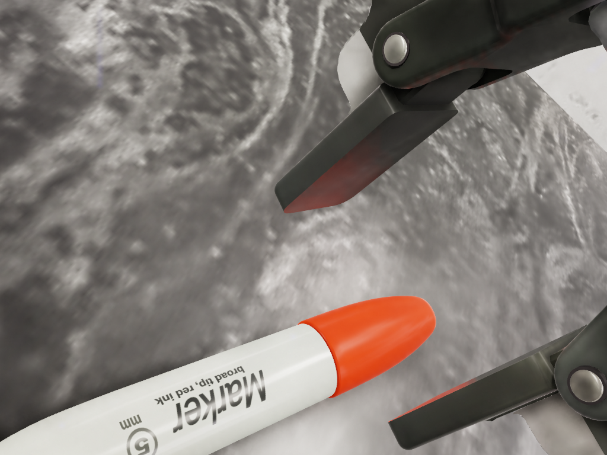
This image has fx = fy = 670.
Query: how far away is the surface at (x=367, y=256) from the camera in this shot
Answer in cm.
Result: 23.0
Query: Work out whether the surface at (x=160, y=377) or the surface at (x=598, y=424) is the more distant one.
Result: surface at (x=160, y=377)
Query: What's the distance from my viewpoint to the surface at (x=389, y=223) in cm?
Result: 24.7
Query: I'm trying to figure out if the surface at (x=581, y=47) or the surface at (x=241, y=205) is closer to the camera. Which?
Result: surface at (x=581, y=47)
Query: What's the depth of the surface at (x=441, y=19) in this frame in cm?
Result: 10.5
